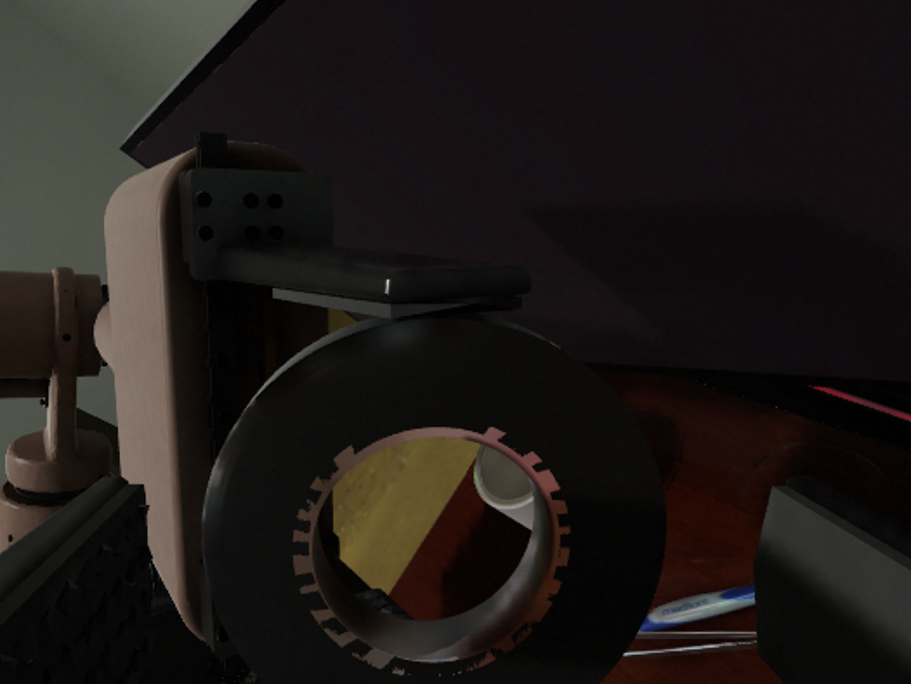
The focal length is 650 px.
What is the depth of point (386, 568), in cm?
175.3
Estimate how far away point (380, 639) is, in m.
0.104
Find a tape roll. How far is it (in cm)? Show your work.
Pixel: (295, 605)
Edges: (203, 512), (665, 512)
Size in the image = 665 - 203 = 462 px
Physical size ≈ 6.9 cm
Distance = focal length * physical size / size in the image = 650 * 6.9 / 462 = 9.7 cm
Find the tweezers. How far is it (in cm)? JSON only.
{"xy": [720, 648], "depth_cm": 38.3}
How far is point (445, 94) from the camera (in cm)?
27.1
